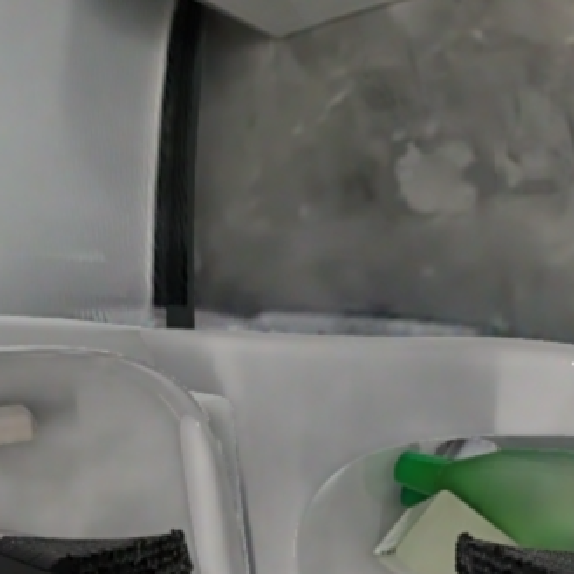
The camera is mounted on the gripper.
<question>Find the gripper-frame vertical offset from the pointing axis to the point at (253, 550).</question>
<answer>It's 9.7 centimeters down in the gripper's frame.</answer>
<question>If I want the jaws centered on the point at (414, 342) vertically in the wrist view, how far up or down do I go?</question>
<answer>Roughly 6.7 centimeters up.</answer>
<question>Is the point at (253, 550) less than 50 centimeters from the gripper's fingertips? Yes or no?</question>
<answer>Yes.</answer>
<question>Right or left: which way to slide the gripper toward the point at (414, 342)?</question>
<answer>I'm going with right.</answer>
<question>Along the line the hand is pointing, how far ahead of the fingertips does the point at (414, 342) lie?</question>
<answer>11.4 centimeters more.</answer>
